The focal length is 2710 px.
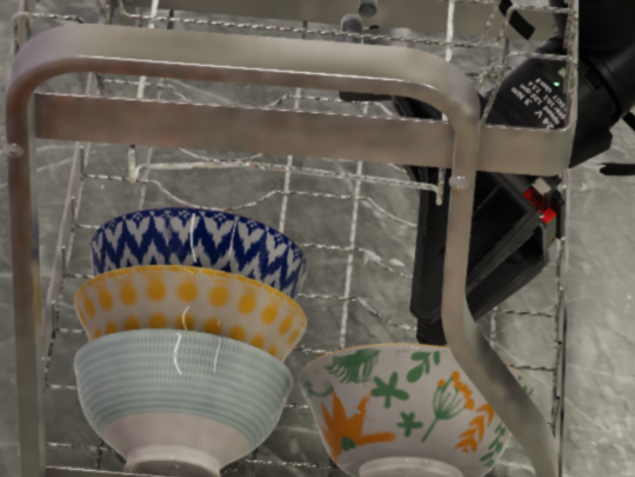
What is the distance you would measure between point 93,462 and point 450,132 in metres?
0.41

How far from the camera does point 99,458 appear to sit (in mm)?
1436

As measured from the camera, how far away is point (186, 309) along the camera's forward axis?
1.39 meters

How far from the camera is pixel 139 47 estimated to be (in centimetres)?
112.3

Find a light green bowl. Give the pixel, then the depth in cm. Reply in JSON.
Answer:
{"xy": [134, 406], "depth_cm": 138.0}

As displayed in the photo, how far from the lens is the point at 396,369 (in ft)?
4.48

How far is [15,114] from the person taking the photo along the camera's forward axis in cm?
115.0

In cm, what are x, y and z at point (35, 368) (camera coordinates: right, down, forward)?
(-13.3, 6.1, 129.4)

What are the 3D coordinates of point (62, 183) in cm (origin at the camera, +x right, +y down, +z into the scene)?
(-15.1, -3.3, 162.1)

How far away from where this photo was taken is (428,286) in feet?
4.46

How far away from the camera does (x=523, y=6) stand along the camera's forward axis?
1.18 meters

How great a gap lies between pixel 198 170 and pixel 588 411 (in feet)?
0.93

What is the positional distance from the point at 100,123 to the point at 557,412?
37.7 centimetres

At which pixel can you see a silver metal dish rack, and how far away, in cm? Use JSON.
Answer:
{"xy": [94, 45], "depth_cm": 112.3}

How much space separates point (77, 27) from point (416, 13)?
531 mm

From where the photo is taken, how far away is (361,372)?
1371mm
